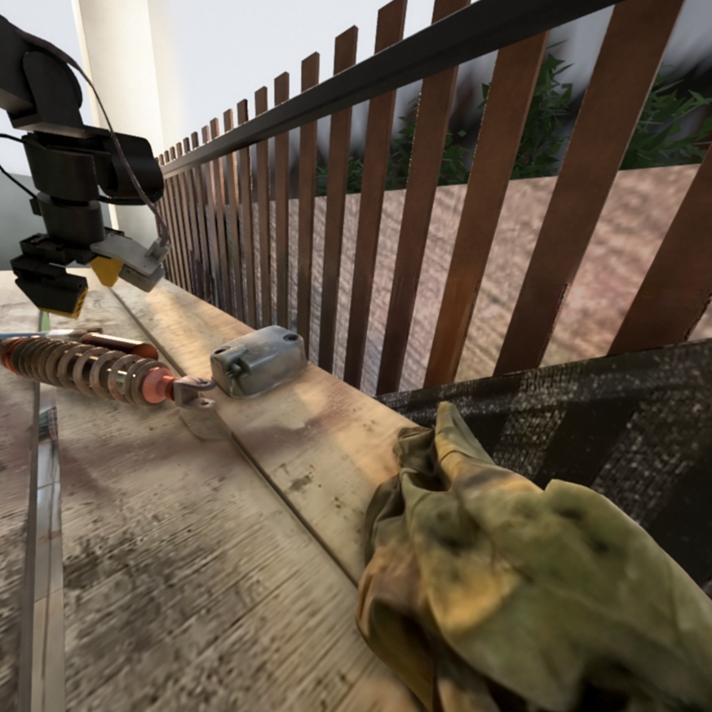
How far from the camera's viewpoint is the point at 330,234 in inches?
22.47

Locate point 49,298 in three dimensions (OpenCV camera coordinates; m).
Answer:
(-0.375, -0.069, 0.346)

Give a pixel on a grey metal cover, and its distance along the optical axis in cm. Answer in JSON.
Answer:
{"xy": [261, 363], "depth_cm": 34.2}

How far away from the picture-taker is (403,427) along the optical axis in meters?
0.29

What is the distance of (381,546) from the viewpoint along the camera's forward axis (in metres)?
0.17

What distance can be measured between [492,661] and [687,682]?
0.214 ft

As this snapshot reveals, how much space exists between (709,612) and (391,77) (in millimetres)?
538

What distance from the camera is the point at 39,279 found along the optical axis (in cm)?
34.0

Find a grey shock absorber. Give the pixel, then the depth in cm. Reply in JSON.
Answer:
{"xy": [140, 372], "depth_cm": 32.1}

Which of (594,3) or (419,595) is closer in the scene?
(419,595)

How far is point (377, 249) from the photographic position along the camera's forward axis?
50.7 centimetres

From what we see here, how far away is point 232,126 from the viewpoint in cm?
77.6

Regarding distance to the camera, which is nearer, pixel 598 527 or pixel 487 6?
pixel 598 527

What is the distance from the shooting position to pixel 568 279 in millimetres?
316

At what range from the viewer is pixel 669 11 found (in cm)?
23.5

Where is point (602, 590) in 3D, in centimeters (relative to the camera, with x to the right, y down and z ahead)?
(7.8, 7.5, 9.3)

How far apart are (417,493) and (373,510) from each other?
6.1 centimetres

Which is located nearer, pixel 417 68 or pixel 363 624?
pixel 363 624

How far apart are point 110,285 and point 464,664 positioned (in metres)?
0.61
